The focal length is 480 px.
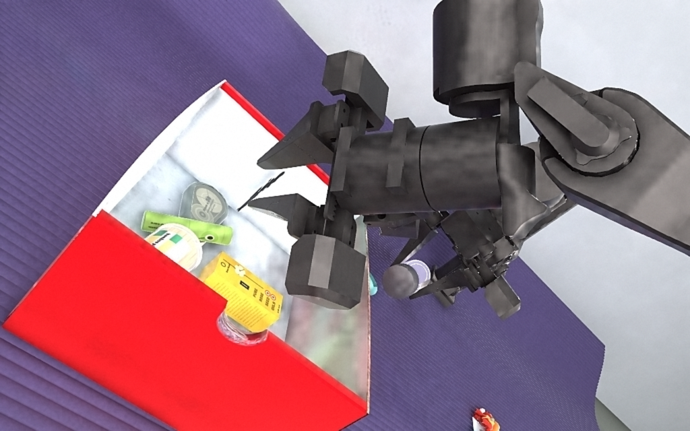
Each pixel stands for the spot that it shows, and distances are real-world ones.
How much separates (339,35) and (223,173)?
47.4 cm

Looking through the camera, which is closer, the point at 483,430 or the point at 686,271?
the point at 483,430

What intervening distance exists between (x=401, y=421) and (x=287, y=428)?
9.88 inches

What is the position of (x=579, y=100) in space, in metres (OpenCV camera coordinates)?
(0.116, -0.057, 0.238)

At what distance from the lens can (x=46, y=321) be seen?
0.903ft

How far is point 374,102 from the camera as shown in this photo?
36.8cm

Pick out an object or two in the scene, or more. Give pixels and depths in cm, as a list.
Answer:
- red animal key ring (488, 423): 65.2 cm
- clear jar (404, 276): 52.9 cm

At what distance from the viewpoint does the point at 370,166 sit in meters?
0.311

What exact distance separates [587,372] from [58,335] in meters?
1.219

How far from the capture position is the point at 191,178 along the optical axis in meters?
0.512

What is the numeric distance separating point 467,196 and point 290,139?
146mm

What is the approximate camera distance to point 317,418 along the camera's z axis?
31.0 cm

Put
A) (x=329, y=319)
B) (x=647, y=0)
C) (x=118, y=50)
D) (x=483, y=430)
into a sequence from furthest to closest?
(x=647, y=0) > (x=483, y=430) > (x=118, y=50) > (x=329, y=319)

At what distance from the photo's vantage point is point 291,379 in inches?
11.54

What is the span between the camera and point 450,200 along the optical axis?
0.295 m

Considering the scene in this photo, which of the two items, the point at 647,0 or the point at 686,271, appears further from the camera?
the point at 686,271

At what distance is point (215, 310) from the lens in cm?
26.7

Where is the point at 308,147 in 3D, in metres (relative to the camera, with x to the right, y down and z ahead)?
(-0.028, -0.052, 0.367)
